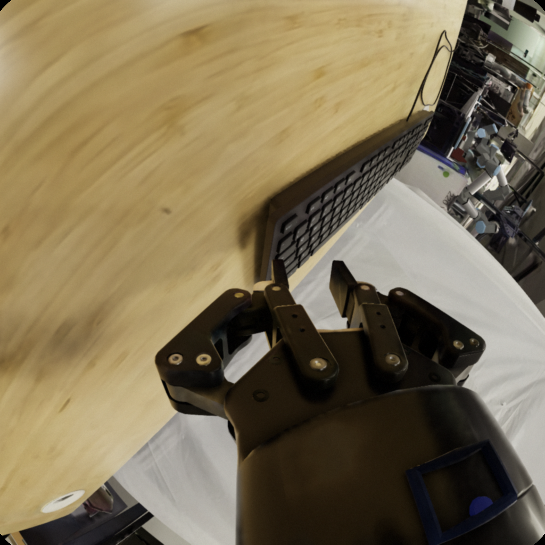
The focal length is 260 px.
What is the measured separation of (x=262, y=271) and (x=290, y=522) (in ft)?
0.656

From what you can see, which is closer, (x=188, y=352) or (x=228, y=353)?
(x=188, y=352)

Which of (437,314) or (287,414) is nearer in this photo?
(287,414)

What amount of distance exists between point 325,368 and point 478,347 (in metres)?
0.071

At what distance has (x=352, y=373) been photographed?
0.262 feet

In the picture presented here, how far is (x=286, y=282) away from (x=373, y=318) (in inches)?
2.10

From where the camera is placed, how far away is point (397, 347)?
8.1cm

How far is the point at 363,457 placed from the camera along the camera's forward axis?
3.2 cm

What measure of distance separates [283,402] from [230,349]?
5.4 centimetres

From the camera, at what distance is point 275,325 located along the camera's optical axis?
0.106 m

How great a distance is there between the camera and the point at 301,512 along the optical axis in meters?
0.029

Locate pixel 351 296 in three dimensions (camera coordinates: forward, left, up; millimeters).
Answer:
(135, -42, -13)

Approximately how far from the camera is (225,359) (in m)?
0.110

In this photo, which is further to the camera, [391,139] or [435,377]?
[391,139]

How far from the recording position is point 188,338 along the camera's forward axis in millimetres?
91

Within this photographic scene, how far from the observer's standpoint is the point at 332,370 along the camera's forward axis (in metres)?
0.073

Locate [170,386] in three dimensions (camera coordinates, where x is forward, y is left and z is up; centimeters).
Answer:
(8.0, 3.6, -4.0)
